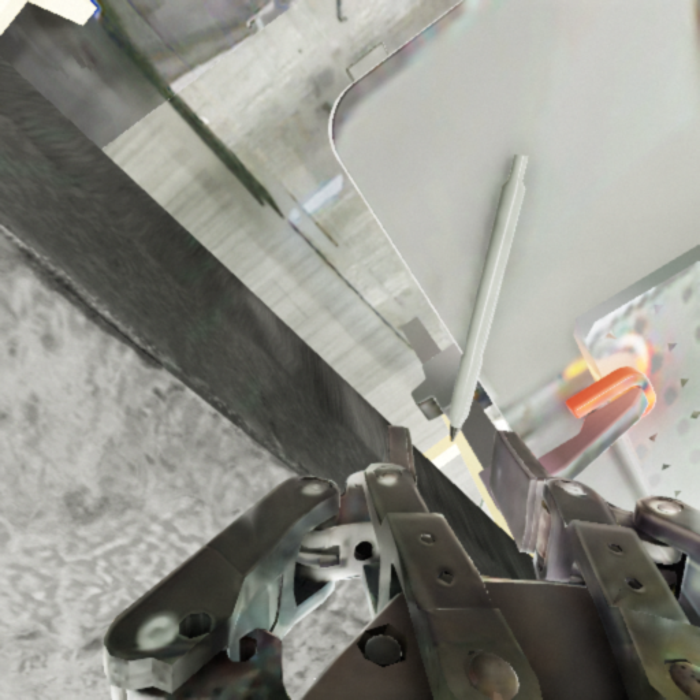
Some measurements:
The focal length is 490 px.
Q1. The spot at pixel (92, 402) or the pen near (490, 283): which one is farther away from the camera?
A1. The pen near (490, 283)

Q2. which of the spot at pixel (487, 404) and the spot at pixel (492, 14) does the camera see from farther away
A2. The spot at pixel (487, 404)

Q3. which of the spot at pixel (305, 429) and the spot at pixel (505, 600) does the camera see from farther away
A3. The spot at pixel (305, 429)

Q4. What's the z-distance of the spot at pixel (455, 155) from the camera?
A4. Around 212 mm

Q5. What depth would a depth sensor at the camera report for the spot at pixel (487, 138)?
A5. Around 210 mm

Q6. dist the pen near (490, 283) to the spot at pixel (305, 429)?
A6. Around 115 mm

